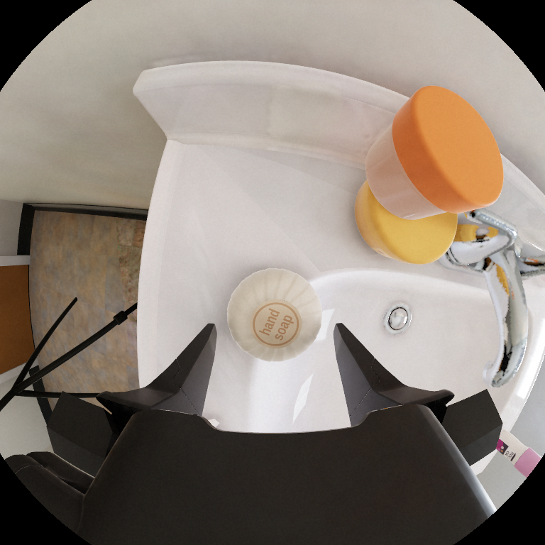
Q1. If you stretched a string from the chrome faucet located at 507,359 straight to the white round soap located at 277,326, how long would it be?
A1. approx. 18.3 centimeters

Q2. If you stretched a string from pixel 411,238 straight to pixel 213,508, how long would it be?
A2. approx. 14.1 centimeters

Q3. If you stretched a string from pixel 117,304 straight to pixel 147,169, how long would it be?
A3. approx. 100.8 centimeters

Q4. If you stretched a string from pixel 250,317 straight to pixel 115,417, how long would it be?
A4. approx. 8.8 centimeters

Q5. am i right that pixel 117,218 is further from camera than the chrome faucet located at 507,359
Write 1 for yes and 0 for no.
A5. 1

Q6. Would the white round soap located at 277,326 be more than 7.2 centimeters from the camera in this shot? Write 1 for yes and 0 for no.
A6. 1

